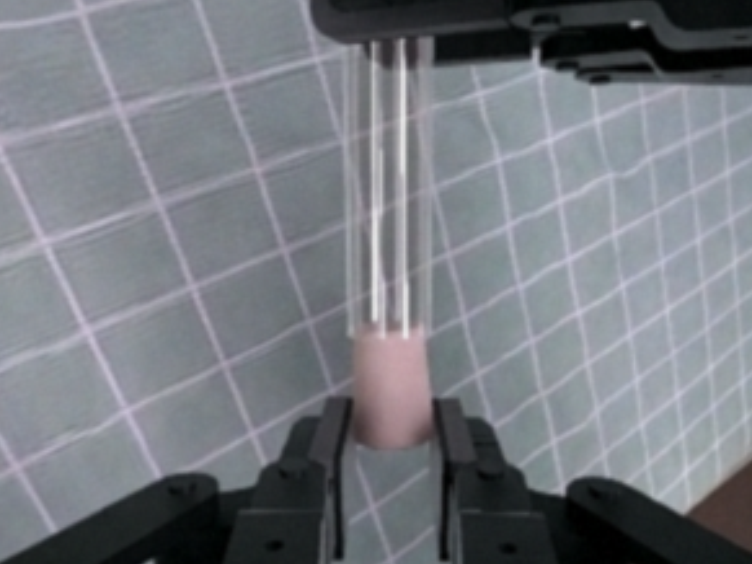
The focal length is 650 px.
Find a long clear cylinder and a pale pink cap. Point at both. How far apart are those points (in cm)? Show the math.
Long clear cylinder: pixel (394, 164), depth ≈ 13.2 cm
Pale pink cap: pixel (381, 381), depth ≈ 14.2 cm
Offset in the image plane ≈ 4.5 cm
Depth offset = 14.2 − 13.2 = 1.0 cm
Total distance = √(offset in the image plane² + depth offset²) = √(4.5² + 1.0²) = 4.6 cm
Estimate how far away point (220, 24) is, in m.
0.277
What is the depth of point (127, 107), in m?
0.262
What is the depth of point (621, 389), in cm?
48.3
